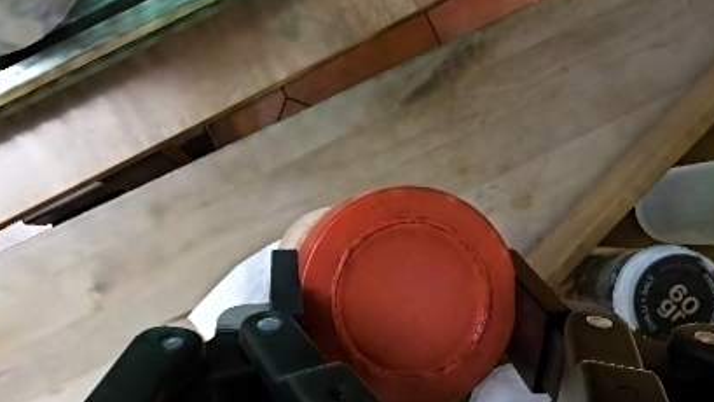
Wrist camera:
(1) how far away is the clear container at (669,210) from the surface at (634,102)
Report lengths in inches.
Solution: Around 3.4 inches.
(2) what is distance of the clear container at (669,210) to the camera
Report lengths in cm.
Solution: Around 36.0 centimeters.
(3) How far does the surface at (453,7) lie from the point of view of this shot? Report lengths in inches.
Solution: Around 53.5 inches.
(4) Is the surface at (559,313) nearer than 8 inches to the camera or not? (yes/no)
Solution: Yes.
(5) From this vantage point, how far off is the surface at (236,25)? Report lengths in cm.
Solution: Around 43.0 centimeters.
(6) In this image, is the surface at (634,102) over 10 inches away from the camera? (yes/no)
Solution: Yes.
